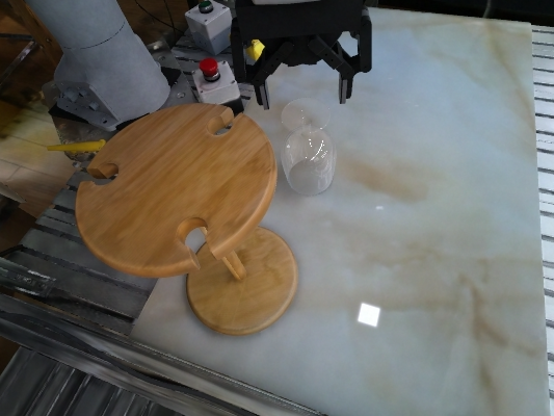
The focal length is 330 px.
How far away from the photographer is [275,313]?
430 mm

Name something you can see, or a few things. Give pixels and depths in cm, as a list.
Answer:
- small white button box (207,31): 69.0 cm
- clear wine glass (300,152): 45.9 cm

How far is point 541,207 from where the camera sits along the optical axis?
470 mm

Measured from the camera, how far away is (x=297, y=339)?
1.393 feet

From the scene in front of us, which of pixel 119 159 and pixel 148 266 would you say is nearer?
pixel 148 266

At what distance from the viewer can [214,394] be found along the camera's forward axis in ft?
1.14

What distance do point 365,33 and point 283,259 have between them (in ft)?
0.96

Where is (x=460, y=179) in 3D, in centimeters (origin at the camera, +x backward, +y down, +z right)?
(-50.9, -4.5, 28.8)

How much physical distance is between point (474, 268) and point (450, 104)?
310mm

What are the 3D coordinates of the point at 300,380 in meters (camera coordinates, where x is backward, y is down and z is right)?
(-0.401, 0.207, 0.029)

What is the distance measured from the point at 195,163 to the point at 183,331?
0.28 meters

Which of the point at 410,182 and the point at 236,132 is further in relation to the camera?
the point at 410,182

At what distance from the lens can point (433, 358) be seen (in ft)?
1.29

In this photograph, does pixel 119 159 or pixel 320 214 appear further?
pixel 320 214

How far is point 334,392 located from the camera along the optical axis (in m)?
0.39

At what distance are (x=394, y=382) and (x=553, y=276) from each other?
0.26m

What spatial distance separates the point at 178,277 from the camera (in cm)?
48.9

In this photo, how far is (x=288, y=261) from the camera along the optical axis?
18.23 inches
